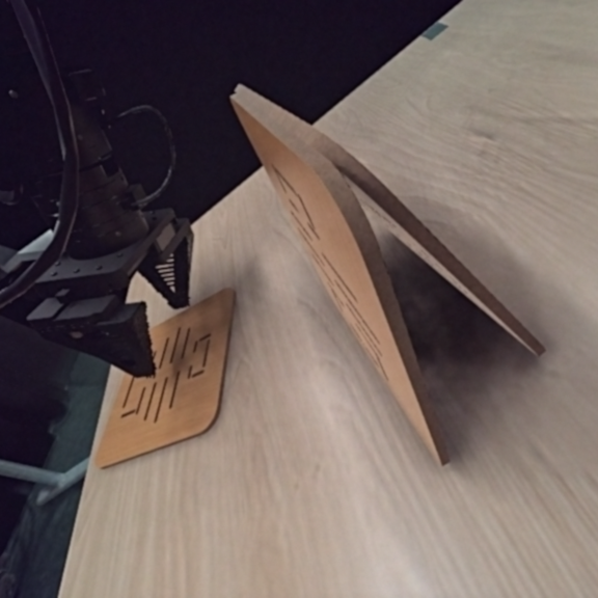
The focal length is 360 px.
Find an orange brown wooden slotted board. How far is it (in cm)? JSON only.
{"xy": [361, 187], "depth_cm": 7.8}
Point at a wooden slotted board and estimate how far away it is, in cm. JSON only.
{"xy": [184, 380], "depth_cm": 29.4}
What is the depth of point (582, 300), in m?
0.162
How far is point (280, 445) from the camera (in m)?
0.210
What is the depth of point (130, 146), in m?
1.210
